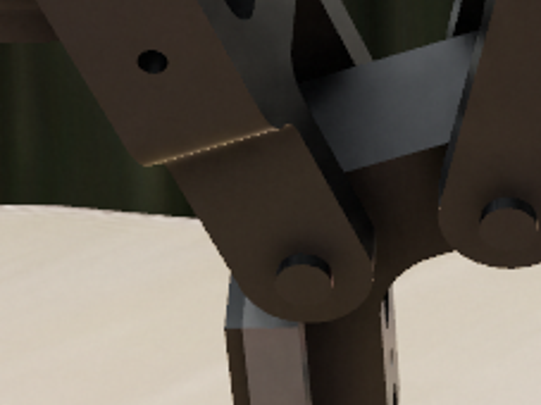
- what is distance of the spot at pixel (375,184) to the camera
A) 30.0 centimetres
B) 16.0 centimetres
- A
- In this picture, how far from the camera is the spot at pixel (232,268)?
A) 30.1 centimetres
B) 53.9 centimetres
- A
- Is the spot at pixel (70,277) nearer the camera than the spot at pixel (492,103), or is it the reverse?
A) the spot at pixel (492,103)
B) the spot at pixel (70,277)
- A
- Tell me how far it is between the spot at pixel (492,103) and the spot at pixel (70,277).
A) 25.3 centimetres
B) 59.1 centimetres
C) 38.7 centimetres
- B
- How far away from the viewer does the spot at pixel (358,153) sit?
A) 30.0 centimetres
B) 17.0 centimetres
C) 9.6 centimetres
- A
